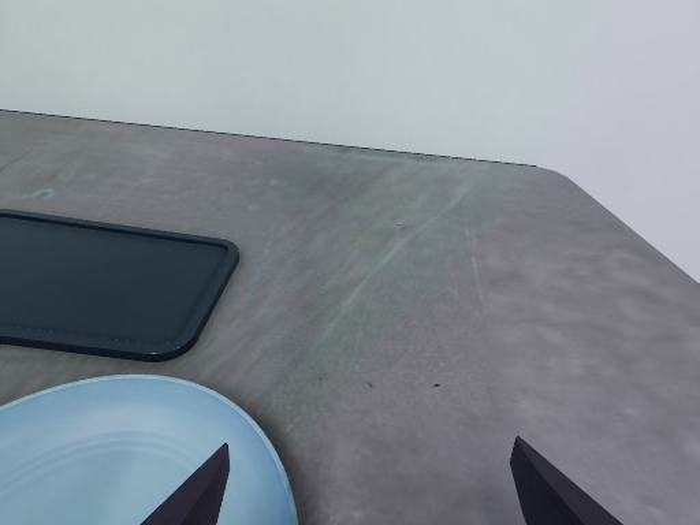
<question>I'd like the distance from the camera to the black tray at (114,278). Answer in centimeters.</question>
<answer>The depth is 33.2 centimetres.</answer>
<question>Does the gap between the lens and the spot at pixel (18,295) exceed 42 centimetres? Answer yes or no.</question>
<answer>No</answer>
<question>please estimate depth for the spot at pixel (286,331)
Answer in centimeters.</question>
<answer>Approximately 31.2 centimetres.</answer>
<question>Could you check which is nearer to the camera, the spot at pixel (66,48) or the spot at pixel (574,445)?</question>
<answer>the spot at pixel (574,445)</answer>
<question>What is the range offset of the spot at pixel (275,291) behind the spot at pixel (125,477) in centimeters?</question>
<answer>14.5 centimetres behind.</answer>
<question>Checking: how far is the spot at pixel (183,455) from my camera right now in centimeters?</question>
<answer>Roughly 21.7 centimetres from the viewpoint.</answer>
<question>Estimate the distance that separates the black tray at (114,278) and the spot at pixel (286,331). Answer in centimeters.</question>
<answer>~16.3 centimetres</answer>
